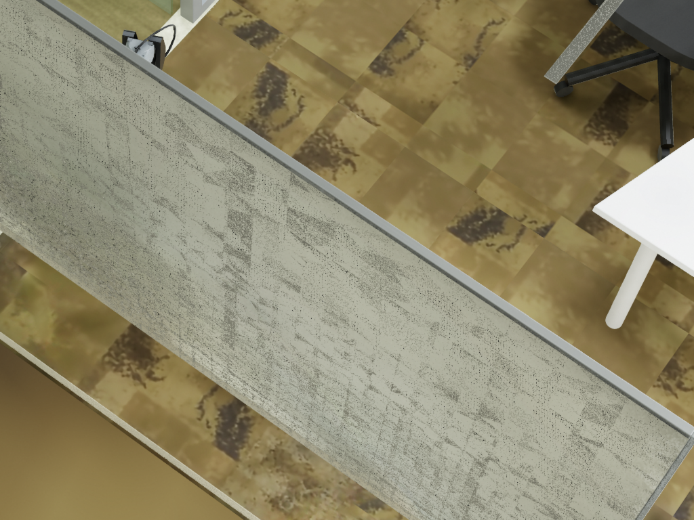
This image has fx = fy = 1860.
**farther from camera: pixel (134,46) than pixel (625,61)? Return a boolean.**
false

**farther from camera: pixel (136,49) than pixel (604,11)? Return a boolean.**
true

**If you stretched a string from pixel (136,49) straight to pixel (671,112), how long would it be? Use metres. Number only.**
1.98

**what depth is pixel (667,82) at
Use metres. Number only.**
5.60

**What's the distance from my viewpoint to pixel (633,29)? Use metres. Number only.**
5.27

**How far off is pixel (671,112) from whoever took this picture? Use metres. Number only.**
5.58

